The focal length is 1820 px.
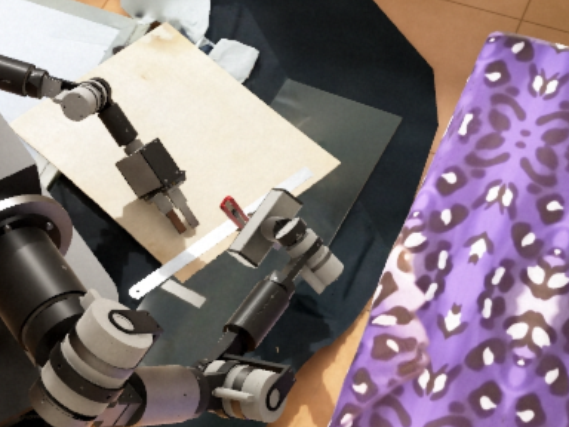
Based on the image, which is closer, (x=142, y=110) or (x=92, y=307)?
(x=92, y=307)

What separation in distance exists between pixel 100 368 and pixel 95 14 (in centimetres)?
146.4

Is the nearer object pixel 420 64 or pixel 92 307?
pixel 92 307

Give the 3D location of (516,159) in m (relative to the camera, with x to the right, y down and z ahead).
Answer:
(0.427, -0.100, 3.337)

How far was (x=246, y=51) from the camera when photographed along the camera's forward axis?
3680 mm

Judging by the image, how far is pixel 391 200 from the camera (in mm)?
3460

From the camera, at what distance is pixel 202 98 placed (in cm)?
359.5

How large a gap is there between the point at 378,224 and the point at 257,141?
11.87 inches

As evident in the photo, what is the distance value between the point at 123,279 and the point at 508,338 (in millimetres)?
734

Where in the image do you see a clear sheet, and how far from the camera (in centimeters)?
(357, 131), 356.6 centimeters

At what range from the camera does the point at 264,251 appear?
3.175 m

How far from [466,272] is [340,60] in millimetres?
697

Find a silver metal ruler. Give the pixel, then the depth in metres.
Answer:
[212, 240], 3.388 metres

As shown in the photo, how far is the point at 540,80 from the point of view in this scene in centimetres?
346.1

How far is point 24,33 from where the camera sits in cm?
370.5

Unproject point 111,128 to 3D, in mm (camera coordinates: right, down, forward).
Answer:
(-315, -156, 3323)

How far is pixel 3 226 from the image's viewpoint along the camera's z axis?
253.8cm

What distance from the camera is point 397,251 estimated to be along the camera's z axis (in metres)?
3.216
